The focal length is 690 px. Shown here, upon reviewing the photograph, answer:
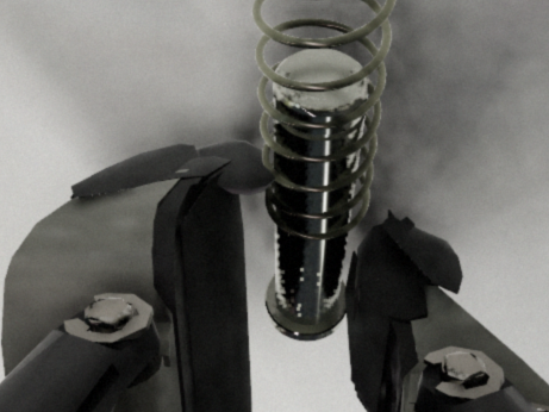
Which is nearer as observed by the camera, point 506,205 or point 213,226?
point 213,226

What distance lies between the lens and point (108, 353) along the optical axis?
67 millimetres

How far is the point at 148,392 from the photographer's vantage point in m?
0.072

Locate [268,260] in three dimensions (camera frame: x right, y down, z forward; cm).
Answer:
(-0.1, 1.1, 13.6)

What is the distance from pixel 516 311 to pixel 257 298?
5.5 cm

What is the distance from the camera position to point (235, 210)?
9.9 cm

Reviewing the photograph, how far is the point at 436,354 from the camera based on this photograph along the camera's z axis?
7.7 cm

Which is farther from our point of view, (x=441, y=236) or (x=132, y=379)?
(x=441, y=236)

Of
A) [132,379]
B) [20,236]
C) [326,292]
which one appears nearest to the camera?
[132,379]

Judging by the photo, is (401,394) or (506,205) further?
(506,205)

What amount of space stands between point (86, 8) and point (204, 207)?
3.3 cm

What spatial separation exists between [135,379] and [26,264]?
0.064ft

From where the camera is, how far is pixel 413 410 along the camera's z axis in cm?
7.7

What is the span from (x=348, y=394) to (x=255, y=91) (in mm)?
102

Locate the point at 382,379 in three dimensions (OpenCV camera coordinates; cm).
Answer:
(1.6, 2.5, 9.8)

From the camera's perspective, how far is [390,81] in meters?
0.100

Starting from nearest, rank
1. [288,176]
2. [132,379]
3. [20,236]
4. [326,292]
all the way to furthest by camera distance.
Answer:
[132,379] < [288,176] < [326,292] < [20,236]

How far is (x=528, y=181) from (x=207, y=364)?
6.0 centimetres

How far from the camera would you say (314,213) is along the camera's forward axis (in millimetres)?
96

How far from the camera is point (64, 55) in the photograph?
10.3 centimetres

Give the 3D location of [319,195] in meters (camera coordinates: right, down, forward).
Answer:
(0.006, -0.001, 0.093)

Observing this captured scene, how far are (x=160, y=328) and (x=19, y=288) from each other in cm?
1.7

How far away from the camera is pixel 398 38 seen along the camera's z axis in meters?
0.094
